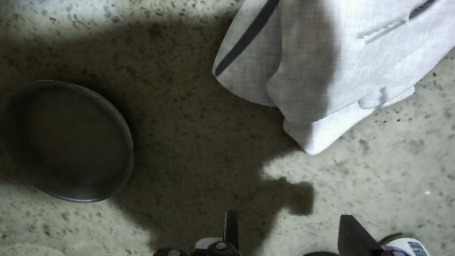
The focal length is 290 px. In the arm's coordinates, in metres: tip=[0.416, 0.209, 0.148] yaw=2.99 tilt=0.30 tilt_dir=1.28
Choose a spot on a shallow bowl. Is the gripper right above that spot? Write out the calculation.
Shallow bowl: pixel (81, 140)
Spot straight below the gripper: (272, 128)
Error right in the picture ≈ -0.196 m
Error up in the picture ≈ -0.025 m
Picture right, in the arm's axes = (cos(yaw), sin(yaw)) = (cos(2.99), sin(2.99)) = (-0.989, 0.151)
Picture up, in the arm's axes = (-sin(yaw), cos(yaw)) = (-0.151, -0.989)
Move = error right × picture right + error up × picture up = -0.196 × (-0.989, 0.151) + (-0.025) × (-0.151, -0.989) = (0.198, -0.005) m
Goal = tip + move = (0.416, 0.209) + (0.198, -0.005) = (0.614, 0.204) m
Distance to move = √(0.198² + (-0.005)²) = 0.198 m
Lined up (within 0.02 m)? 0.198 ≥ 0.02, so no
